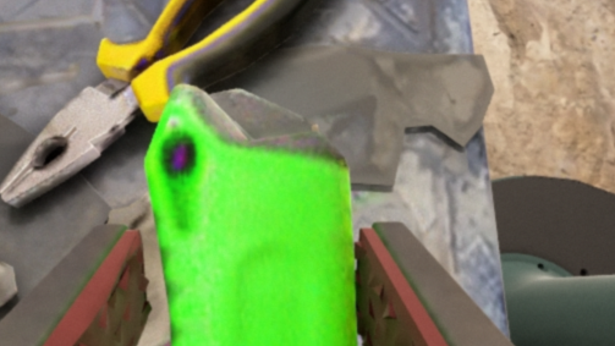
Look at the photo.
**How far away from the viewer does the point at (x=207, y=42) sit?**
Looks like 18.8 centimetres.

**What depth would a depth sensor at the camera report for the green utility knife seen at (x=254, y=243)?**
Looks like 6.9 centimetres.

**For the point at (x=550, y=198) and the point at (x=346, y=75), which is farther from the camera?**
Farther: the point at (x=550, y=198)

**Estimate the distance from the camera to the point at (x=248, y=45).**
Looks like 19.0 centimetres.

